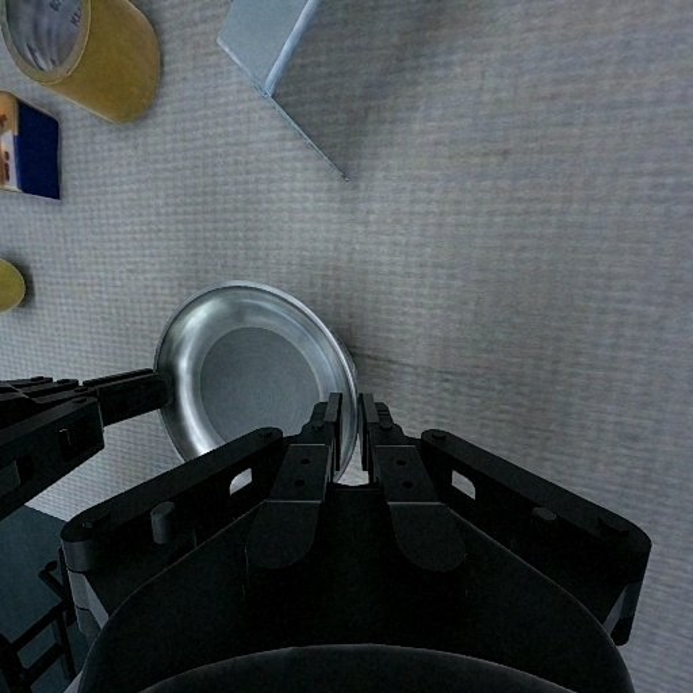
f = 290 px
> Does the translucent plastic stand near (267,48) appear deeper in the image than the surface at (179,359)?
No
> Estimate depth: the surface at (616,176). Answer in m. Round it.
Somewhere near 0.18 m.
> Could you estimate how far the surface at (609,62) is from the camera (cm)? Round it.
Close to 18 cm.
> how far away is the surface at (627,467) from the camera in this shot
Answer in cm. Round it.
21 cm, roughly.
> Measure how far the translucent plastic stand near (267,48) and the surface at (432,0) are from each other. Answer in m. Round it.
Estimated: 0.15 m.
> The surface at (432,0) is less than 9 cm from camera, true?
No
